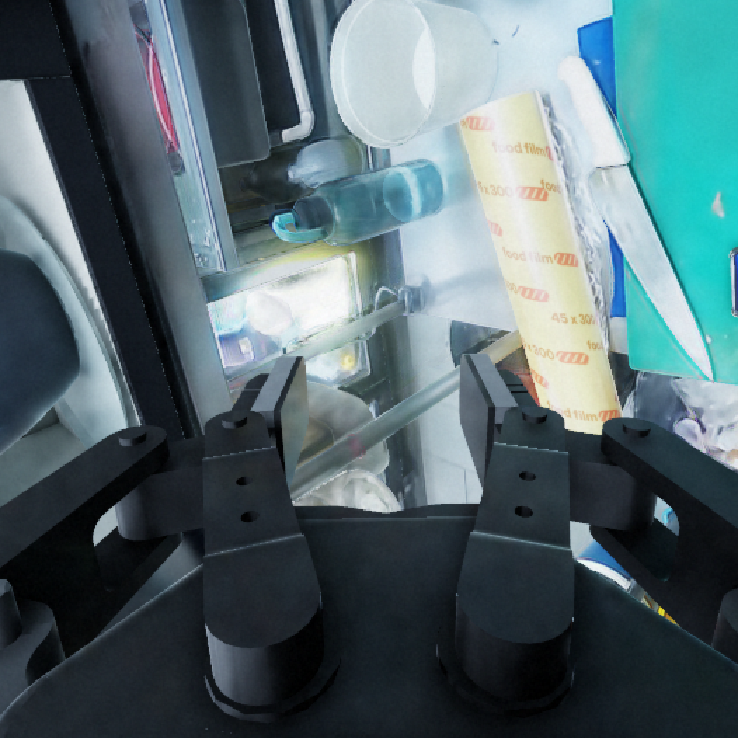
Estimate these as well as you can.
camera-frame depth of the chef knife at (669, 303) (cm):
64.7
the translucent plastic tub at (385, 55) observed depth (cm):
75.0
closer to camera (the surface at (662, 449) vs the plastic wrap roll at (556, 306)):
surface at (662, 449)
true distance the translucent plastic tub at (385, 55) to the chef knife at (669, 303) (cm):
51.0
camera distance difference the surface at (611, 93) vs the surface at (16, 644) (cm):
54.3
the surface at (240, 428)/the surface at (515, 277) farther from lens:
surface at (515, 277)
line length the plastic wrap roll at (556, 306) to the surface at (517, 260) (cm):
7.7
